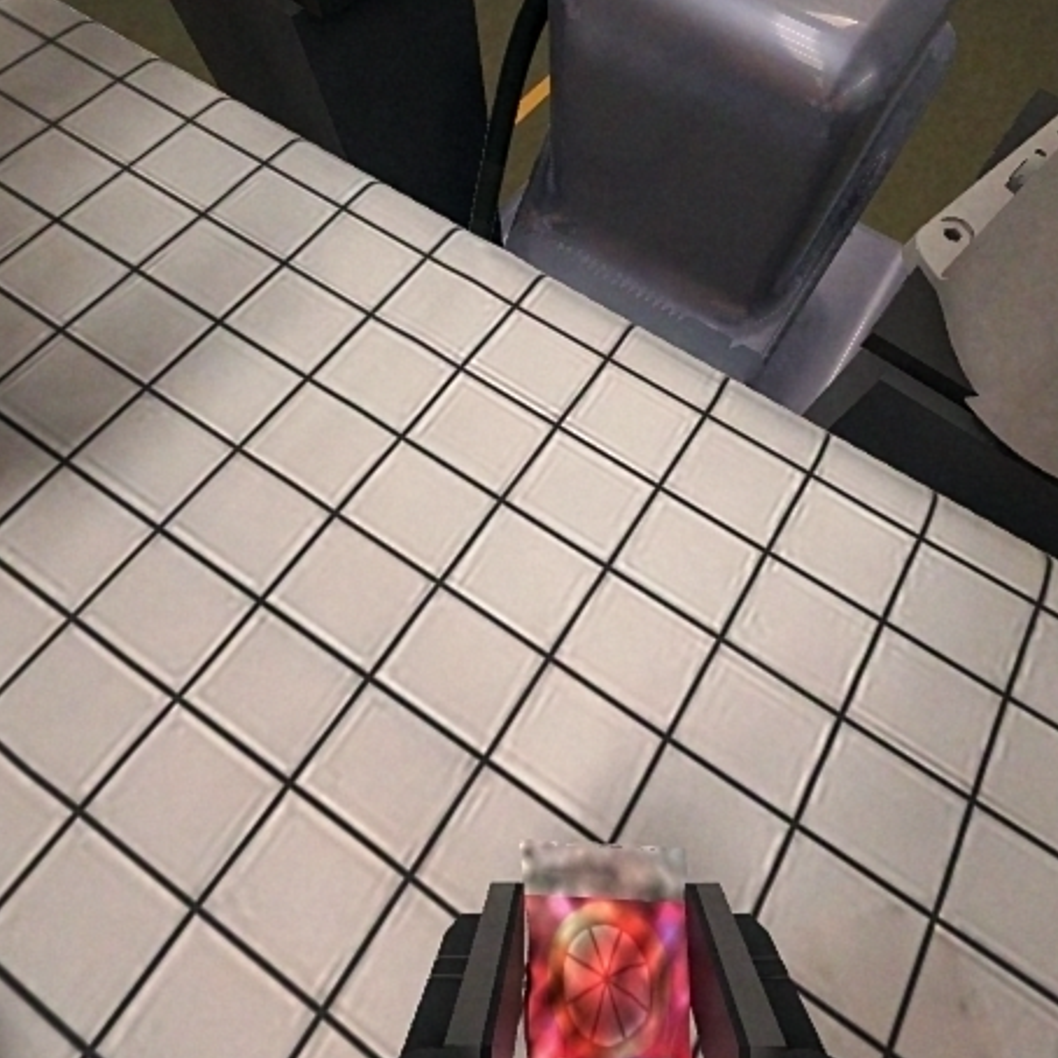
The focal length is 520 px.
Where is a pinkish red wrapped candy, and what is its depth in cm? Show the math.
Location: (576, 991)
Opposite edges: (526, 956), (687, 954)
Apparent span = sqrt((687 - 526)**2 + (956 - 954)**2) = 161 px
True span ~ 3.2 cm
Distance from the camera = focal length * true span / apparent span = 520 * 3.2 / 161 = 10.3 cm
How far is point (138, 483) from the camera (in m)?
0.192
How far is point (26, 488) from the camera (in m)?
0.189
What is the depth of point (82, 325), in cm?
21.2
